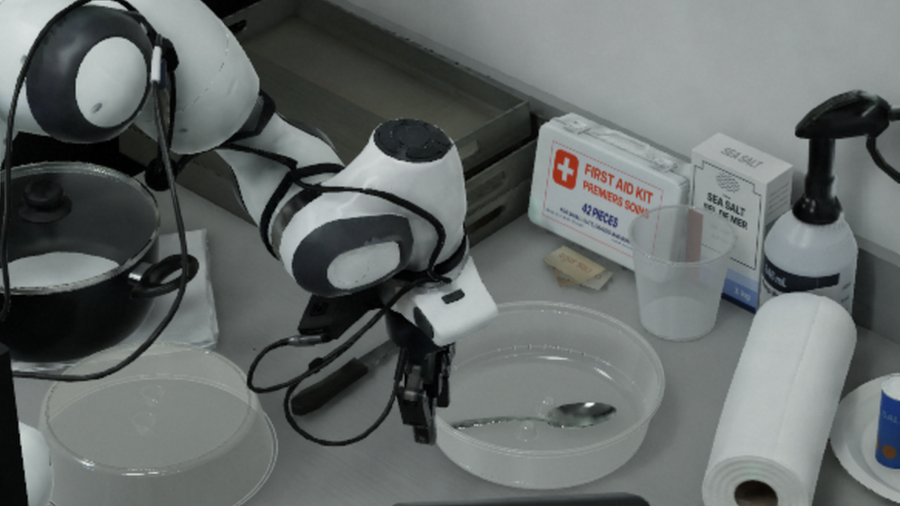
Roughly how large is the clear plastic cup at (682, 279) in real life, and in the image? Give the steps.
True size ≈ 14.7 cm
Endpoints: (682, 204), (682, 340)
Apparent size = 340 - 204 = 136 px
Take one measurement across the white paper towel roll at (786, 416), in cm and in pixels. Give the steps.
True size ≈ 10.5 cm
Endpoints: (725, 401), (830, 428)
Apparent size = √((830 - 725)² + (428 - 401)²) = 108 px
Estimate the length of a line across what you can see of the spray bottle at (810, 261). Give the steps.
True size ≈ 9.6 cm
Endpoints: (762, 257), (856, 265)
Apparent size = √((856 - 762)² + (265 - 257)²) = 94 px
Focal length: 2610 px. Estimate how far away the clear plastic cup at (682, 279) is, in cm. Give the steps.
Depth = focal length · true size / apparent size = 2610 · 14.7 / 136 = 282.1 cm
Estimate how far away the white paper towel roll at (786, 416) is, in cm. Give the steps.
Depth = focal length · true size / apparent size = 2610 · 10.5 / 108 = 253.8 cm
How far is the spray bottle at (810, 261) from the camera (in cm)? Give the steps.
Depth = focal length · true size / apparent size = 2610 · 9.6 / 94 = 266.6 cm
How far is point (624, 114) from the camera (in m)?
2.961
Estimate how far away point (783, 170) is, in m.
2.753
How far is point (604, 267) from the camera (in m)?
2.915
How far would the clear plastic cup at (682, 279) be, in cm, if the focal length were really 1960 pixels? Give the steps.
Depth = focal length · true size / apparent size = 1960 · 14.7 / 136 = 211.9 cm
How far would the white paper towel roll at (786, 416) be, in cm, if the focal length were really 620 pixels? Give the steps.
Depth = focal length · true size / apparent size = 620 · 10.5 / 108 = 60.3 cm
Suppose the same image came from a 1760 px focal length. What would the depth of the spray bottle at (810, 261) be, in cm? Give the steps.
Depth = focal length · true size / apparent size = 1760 · 9.6 / 94 = 179.7 cm
